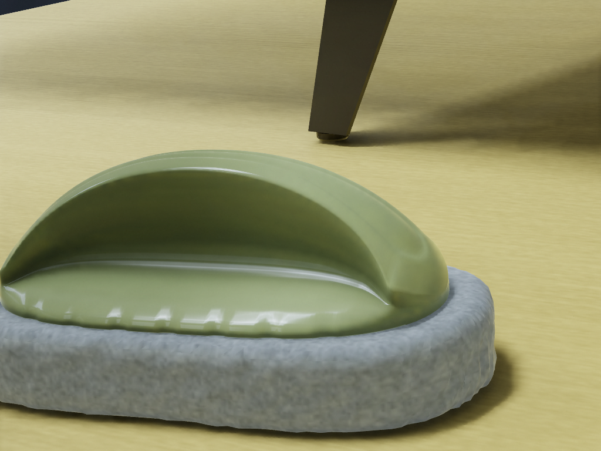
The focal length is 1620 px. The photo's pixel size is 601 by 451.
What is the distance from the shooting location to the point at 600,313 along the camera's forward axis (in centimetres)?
45.6

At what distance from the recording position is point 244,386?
38.5 cm

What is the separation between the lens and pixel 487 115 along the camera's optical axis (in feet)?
2.37

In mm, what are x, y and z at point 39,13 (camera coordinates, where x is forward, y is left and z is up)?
(1156, 186, 151)

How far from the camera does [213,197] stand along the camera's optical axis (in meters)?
0.41

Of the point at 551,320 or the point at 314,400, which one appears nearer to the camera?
the point at 314,400

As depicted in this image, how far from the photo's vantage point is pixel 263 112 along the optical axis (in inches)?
30.01

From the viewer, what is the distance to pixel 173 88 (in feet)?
2.75

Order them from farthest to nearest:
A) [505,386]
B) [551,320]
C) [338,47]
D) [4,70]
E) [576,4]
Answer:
[576,4] → [4,70] → [338,47] → [551,320] → [505,386]

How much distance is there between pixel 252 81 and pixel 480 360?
18.08 inches

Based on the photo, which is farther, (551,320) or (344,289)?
(551,320)

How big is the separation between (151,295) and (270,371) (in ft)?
0.14

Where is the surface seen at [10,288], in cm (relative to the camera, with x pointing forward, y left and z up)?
(42.4, 7.6, -1.6)

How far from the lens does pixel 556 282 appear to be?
48.6cm

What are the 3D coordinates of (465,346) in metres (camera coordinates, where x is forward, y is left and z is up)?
(0.392, -0.040, -0.029)

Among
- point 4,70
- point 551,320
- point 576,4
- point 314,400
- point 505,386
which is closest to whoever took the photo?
point 314,400

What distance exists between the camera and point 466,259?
51.5cm

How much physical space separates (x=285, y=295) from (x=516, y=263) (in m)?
0.13

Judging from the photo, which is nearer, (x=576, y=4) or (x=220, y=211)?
(x=220, y=211)

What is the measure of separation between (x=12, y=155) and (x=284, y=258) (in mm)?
326

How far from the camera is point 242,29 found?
101.9 cm

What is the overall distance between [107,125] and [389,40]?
0.787ft

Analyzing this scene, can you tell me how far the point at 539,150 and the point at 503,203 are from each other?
0.269 feet
